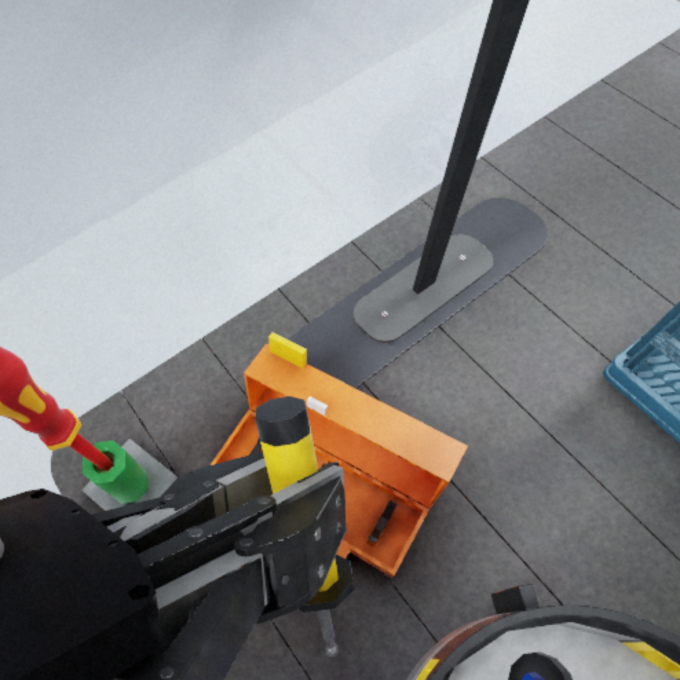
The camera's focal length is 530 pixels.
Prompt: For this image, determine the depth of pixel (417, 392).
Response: approx. 17.5 inches

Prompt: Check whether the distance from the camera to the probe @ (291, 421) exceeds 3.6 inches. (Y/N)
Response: Y

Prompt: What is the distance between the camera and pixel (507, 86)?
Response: approx. 67.9 inches

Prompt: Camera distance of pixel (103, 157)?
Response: approx. 61.6 inches

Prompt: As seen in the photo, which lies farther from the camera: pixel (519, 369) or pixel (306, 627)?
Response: pixel (519, 369)

